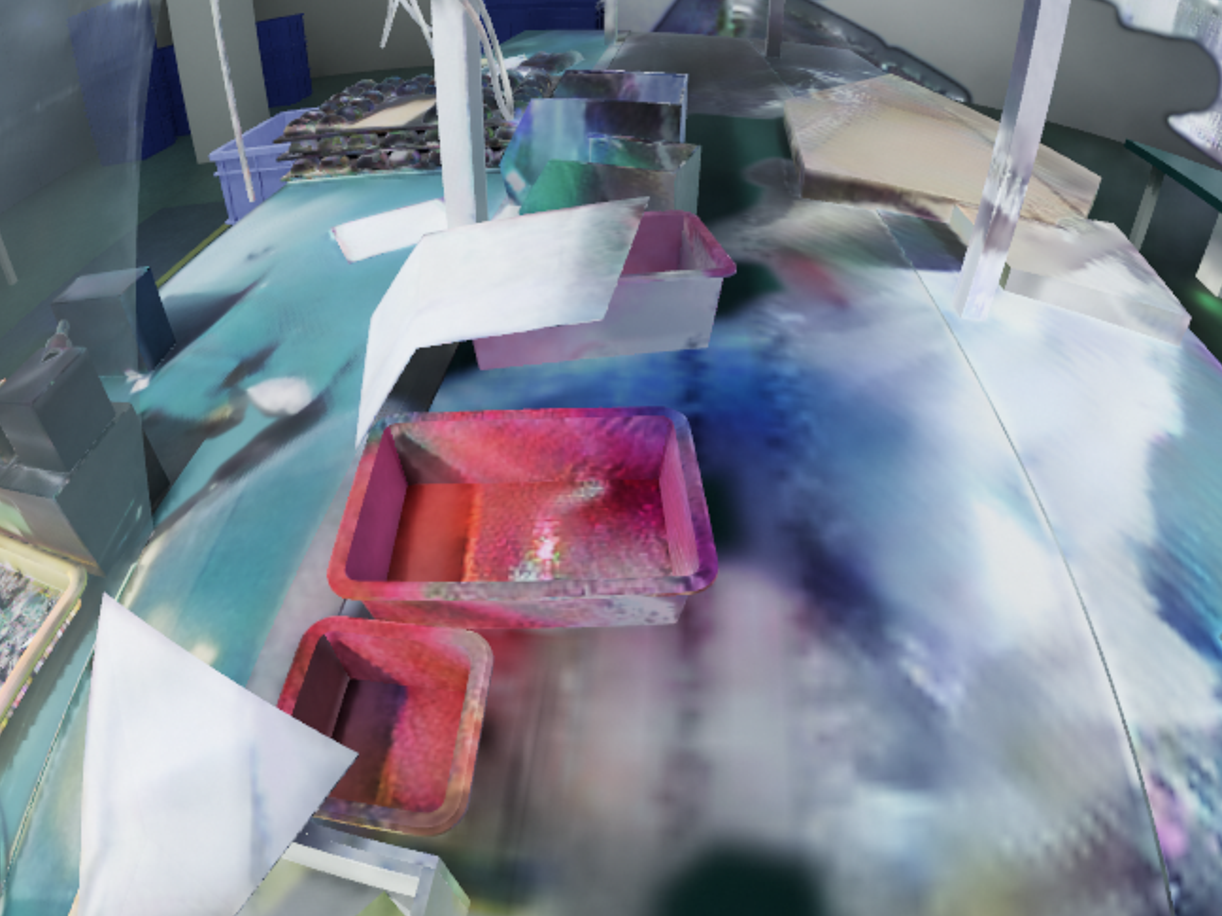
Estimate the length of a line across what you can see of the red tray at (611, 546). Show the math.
True size ~ 21.8 cm
Opposite edges: (340, 523), (708, 514)
Size in the image = sqrt((708 - 340)**2 + (523 - 514)**2) = 368 px
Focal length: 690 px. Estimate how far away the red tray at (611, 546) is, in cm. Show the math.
Depth = focal length * true size / size in the image = 690 * 21.8 / 368 = 40.9 cm
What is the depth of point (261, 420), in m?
0.548
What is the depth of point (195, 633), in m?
0.381
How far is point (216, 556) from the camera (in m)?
0.431
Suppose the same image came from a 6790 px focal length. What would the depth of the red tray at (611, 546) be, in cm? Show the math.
Depth = focal length * true size / size in the image = 6790 * 21.8 / 368 = 402.2 cm
